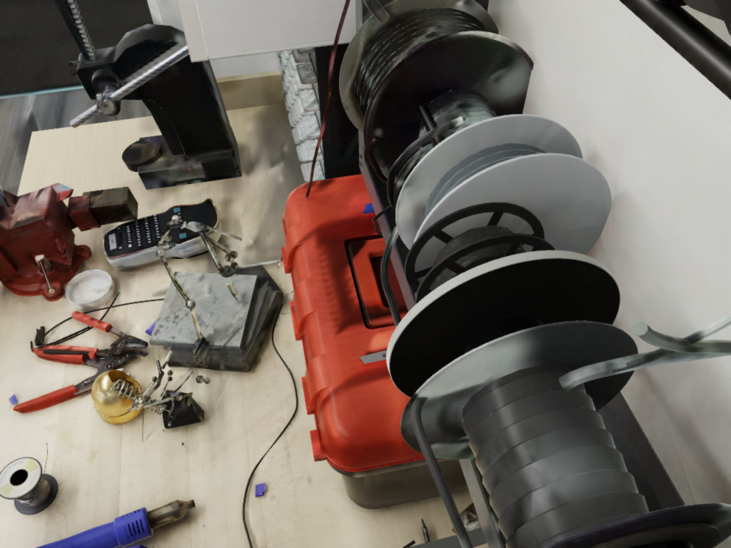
> Determine whether the soldering iron spring stand located at (188, 409) or pixel (562, 320) is closer to the camera.
It looks like pixel (562, 320) is nearer.
> what depth is pixel (71, 404) at
I'd estimate 91.0 cm.
> What depth does the camera see the white round dish located at (80, 290) at?
105.6 cm from the camera.
> How far from the solder wire spool located at (21, 470) is the soldering iron spring stand located at (188, 409)?
About 21.8 cm apart.
> Which sits closer to the camera, the red handled pliers located at (68, 393) or the solder wire spool located at (21, 470), in this frame?
It looks like the solder wire spool is nearer.
> Which one is closer to the lens, pixel (227, 440) or pixel (613, 477), in this image?
pixel (613, 477)
> Figure out whether pixel (430, 153) or pixel (98, 389) is nearer the camera.
Pixel (430, 153).
> Can you tell how far pixel (360, 389) is from the camera?
It's about 67.0 cm away.
